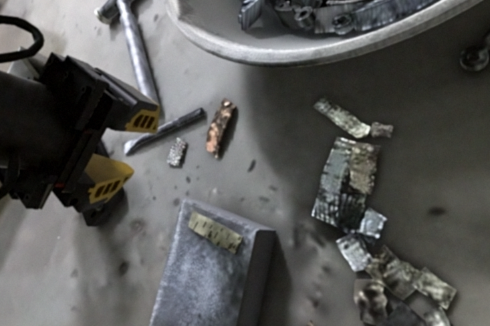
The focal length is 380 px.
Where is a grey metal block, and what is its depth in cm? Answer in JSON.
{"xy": [220, 294], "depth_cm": 32.4}
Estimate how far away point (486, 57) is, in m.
0.268
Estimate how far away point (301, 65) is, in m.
0.251
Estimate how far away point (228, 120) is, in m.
0.398
